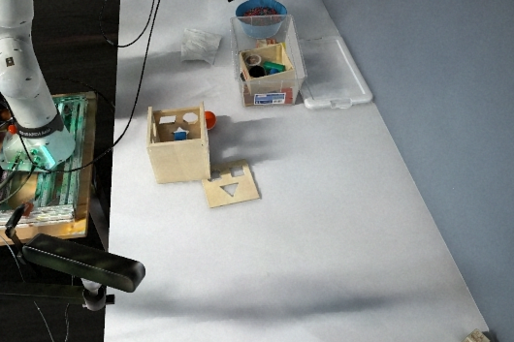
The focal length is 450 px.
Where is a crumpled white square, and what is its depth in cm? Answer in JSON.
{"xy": [208, 44], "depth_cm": 153.1}
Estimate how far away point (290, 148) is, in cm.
121.4
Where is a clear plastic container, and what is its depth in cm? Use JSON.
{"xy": [253, 90], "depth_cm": 125.8}
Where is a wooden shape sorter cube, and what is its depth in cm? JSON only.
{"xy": [188, 158], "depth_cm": 108.6}
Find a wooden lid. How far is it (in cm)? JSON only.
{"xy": [222, 198], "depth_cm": 111.2}
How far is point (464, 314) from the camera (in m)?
0.91
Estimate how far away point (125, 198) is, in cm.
113.4
